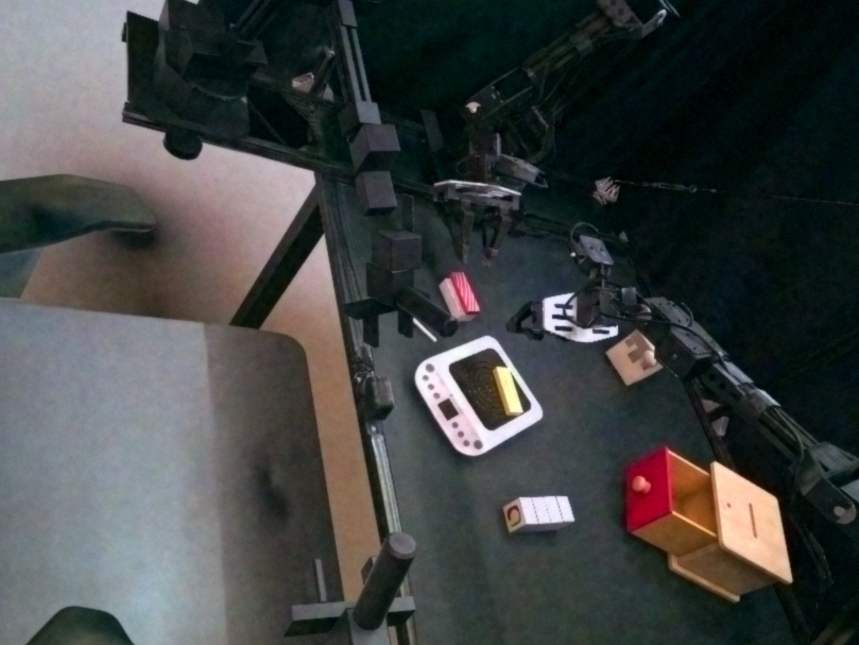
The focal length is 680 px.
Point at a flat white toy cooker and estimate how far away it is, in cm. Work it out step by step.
Pixel: (444, 387)
Edge pixels: (449, 349), (504, 440)
Size in pixels = sqrt((504 - 449)^2 + (440 - 349)^2) = 106 px
Real size: about 15.3 cm
Depth = focal length * real size / size in pixels = 680 * 15.3 / 106 = 98.2 cm
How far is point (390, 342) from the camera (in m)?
0.984
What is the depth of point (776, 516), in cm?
110.4
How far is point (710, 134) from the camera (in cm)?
141.1
